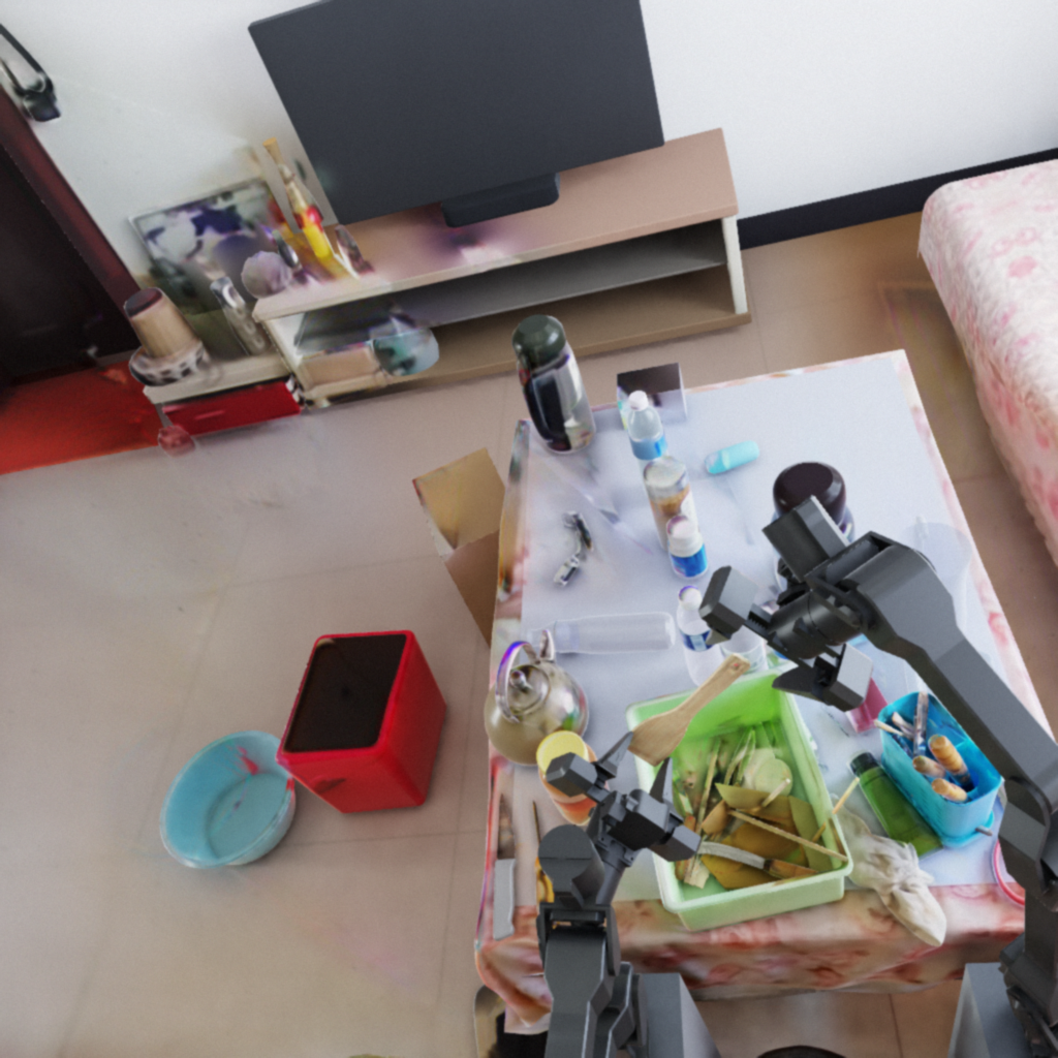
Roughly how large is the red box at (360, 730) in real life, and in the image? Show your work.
Actual span ≈ 41.1 cm
Edge pixels: (342, 813), (383, 631)
Span in pixels = √((383 - 342)² + (813 - 631)²) = 187 px
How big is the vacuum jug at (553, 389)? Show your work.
Actual span ≈ 30.2 cm
Edge pixels: (529, 316), (574, 452)
Span in pixels = √((574 - 529)² + (452 - 316)²) = 143 px
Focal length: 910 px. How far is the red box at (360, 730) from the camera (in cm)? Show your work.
Depth = focal length · actual span / span in pixels = 910 · 41.1 / 187 = 200.0 cm
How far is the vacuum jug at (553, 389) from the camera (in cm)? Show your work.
Depth = focal length · actual span / span in pixels = 910 · 30.2 / 143 = 192.2 cm
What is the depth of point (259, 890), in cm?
194.8
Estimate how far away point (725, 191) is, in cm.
248.7
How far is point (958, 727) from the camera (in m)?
1.157
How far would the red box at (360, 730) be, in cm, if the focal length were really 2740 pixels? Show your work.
Depth = focal length · actual span / span in pixels = 2740 · 41.1 / 187 = 602.2 cm
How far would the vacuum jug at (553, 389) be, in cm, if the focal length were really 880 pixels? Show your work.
Depth = focal length · actual span / span in pixels = 880 · 30.2 / 143 = 185.8 cm
